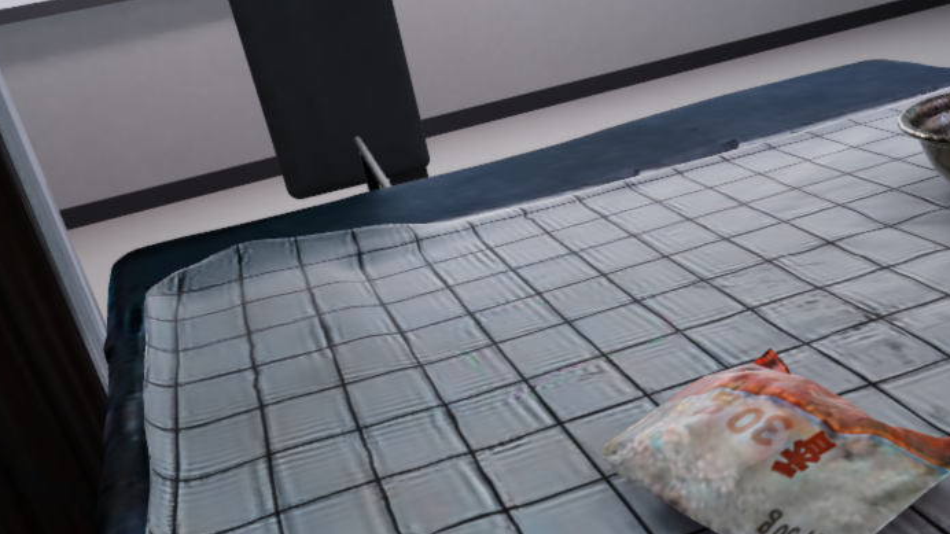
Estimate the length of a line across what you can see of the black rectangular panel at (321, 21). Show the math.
True size ≈ 21.8 cm
Endpoints: (241, 41), (393, 5)
Size in pixels = √((393 - 241)² + (41 - 5)²) = 156 px
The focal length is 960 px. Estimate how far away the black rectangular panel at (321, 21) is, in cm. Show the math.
Distance from the camera = focal length · true size / size in pixels = 960 · 21.8 / 156 = 134.2 cm
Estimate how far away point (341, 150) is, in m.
1.43
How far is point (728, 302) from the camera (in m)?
0.47
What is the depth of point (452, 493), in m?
0.36
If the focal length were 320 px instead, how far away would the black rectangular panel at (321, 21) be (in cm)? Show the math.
Distance from the camera = focal length · true size / size in pixels = 320 · 21.8 / 156 = 44.7 cm
